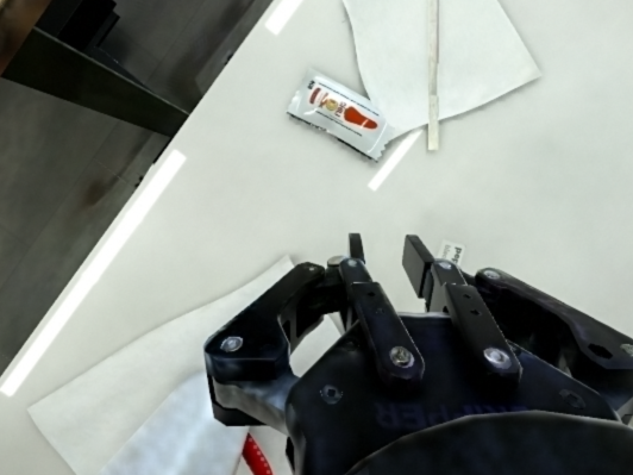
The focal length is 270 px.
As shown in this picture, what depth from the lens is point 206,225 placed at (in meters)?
0.249

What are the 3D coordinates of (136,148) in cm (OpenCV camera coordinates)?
(-70.4, -36.2, 111.5)

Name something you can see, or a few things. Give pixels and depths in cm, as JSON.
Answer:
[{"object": "stir stick", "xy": [434, 82], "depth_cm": 20.9}, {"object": "small white red packet", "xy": [327, 107], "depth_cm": 21.5}]

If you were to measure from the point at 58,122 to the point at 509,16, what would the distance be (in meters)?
1.509

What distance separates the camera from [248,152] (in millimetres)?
236

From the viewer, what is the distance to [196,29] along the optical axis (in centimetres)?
102.4

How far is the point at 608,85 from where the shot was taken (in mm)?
202

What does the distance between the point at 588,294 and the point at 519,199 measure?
0.111 m

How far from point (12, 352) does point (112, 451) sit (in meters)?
1.502

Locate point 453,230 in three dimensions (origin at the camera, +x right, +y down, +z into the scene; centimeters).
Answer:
(12.5, -0.8, 23.2)

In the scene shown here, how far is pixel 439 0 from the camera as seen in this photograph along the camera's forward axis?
20.0 cm

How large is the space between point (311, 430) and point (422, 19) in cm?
27.8

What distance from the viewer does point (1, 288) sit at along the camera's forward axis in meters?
1.252

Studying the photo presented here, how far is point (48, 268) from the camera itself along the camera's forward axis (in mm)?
1223

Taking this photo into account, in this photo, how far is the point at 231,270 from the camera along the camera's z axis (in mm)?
254

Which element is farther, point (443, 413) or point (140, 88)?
point (140, 88)

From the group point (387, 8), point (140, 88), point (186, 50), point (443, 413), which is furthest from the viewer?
point (186, 50)

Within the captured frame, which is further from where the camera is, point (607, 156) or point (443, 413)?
point (607, 156)
